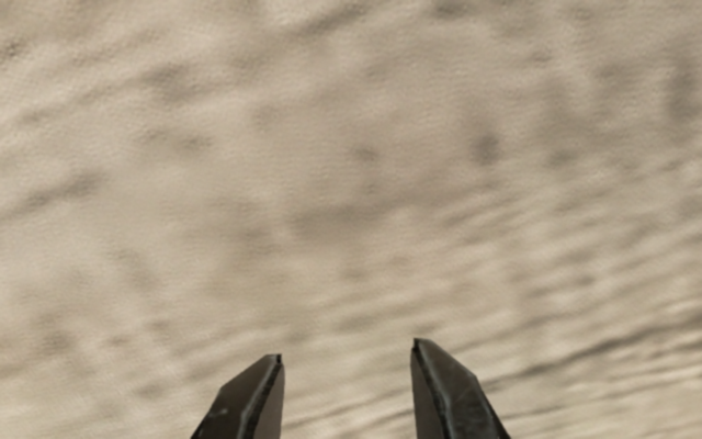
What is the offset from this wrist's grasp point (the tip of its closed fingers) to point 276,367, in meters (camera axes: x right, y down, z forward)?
(-0.014, 0.000, -0.006)

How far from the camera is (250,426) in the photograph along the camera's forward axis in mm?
68

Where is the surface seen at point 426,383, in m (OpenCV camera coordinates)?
(0.013, 0.028, 0.076)

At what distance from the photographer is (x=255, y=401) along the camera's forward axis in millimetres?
75

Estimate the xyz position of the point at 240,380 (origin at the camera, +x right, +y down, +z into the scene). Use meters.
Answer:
(-0.020, 0.030, 0.082)

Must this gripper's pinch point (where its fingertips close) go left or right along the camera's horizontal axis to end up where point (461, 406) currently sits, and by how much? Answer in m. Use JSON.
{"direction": "right", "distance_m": 0.017}

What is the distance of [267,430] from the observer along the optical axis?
0.249 ft

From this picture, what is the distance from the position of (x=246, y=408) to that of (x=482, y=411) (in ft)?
0.12

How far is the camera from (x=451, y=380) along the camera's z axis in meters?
0.07

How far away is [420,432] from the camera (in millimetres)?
81

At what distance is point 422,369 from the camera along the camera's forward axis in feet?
0.27

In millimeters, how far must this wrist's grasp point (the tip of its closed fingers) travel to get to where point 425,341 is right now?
18

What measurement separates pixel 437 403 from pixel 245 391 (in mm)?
33

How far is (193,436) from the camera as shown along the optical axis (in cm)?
7.2

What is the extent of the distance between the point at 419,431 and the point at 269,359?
0.110ft

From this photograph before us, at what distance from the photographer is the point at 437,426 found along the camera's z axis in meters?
0.07

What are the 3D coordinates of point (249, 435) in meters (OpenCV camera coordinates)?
(-0.015, 0.032, 0.066)

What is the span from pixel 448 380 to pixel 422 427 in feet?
0.04

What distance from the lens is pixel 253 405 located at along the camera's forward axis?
0.07m
